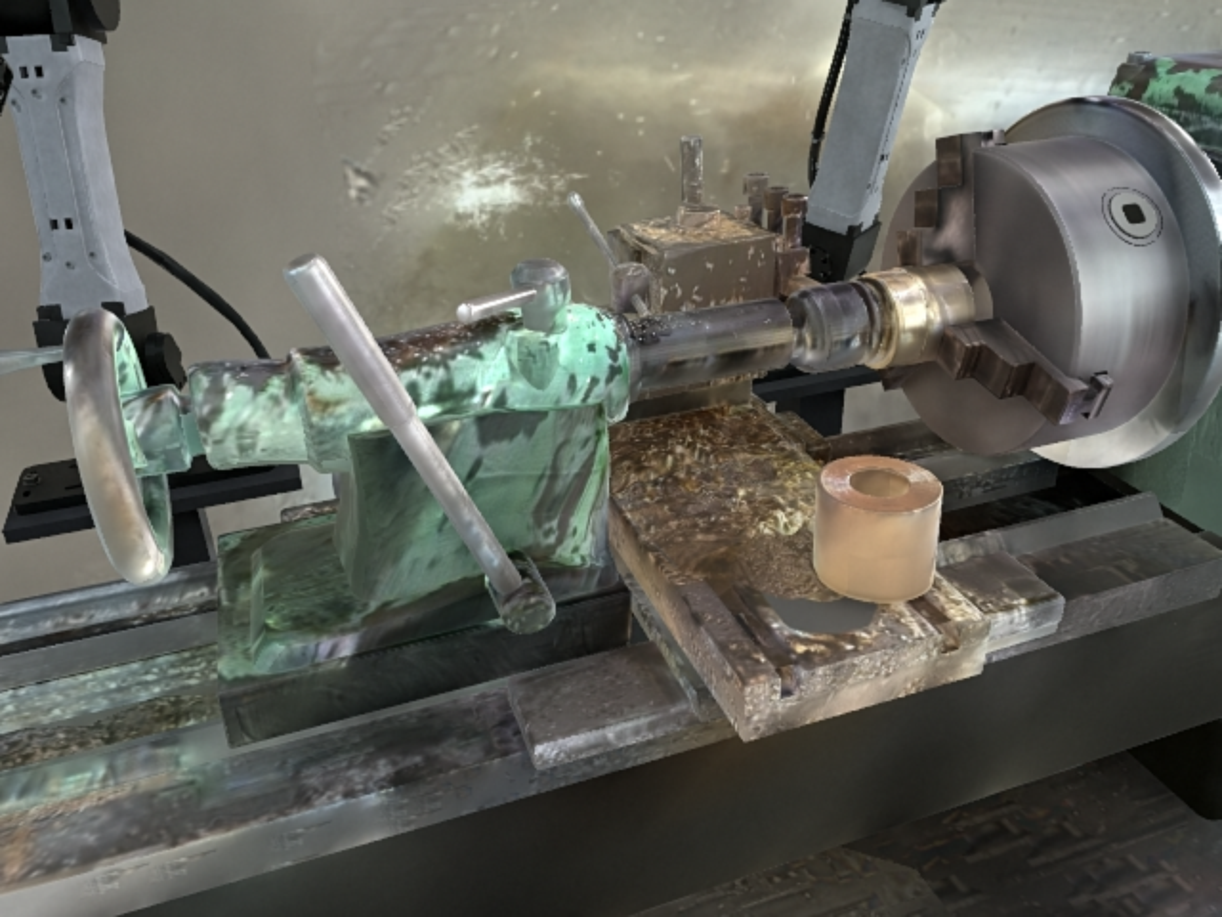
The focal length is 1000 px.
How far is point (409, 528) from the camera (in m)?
0.450
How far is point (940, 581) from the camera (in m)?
0.449
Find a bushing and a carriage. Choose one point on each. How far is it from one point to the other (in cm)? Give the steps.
Bushing: pixel (873, 516), depth ≈ 42.0 cm
Carriage: pixel (772, 627), depth ≈ 42.5 cm
Offset across the image ≈ 6.3 cm
Depth offset = 42.5 - 42.0 = 0.5 cm
Distance = sqrt(offset across the image^2 + depth offset^2) = sqrt(6.3^2 + 0.5^2) = 6.3 cm
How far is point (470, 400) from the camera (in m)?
0.449
